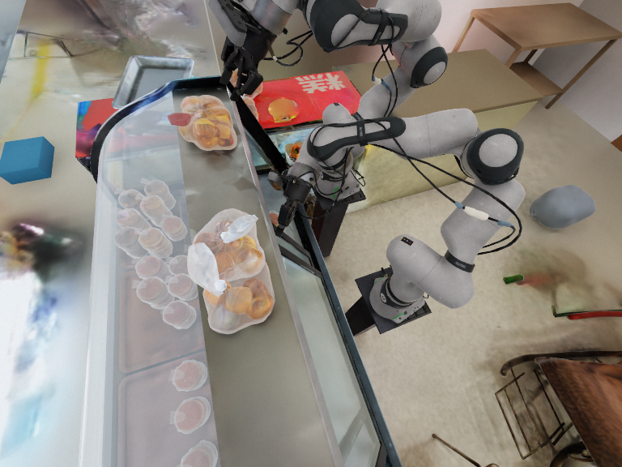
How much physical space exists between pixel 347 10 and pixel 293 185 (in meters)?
0.426

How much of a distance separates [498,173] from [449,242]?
0.635 ft

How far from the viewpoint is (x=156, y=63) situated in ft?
3.681

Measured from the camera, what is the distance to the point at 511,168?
1.789ft

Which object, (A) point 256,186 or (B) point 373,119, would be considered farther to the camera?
(A) point 256,186

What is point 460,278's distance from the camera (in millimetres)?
655

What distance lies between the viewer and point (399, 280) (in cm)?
76.7

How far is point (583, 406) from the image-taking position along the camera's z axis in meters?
1.235

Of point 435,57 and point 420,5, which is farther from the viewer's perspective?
point 435,57

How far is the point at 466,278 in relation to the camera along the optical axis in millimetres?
658

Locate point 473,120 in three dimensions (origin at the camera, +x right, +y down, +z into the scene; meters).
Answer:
(0.384, -0.267, 0.605)

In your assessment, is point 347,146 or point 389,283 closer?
point 347,146

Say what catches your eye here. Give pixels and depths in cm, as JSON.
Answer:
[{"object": "rocking chair", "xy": [602, 431], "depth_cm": 118.5}, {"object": "golden-orange disc", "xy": [287, 106], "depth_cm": 128.0}]

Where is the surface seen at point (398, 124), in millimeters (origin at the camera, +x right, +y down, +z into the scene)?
(215, -268, 630)

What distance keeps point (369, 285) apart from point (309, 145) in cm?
64.2

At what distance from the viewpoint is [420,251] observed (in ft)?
2.285

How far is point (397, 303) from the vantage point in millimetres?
872

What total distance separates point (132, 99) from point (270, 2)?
32.46 inches
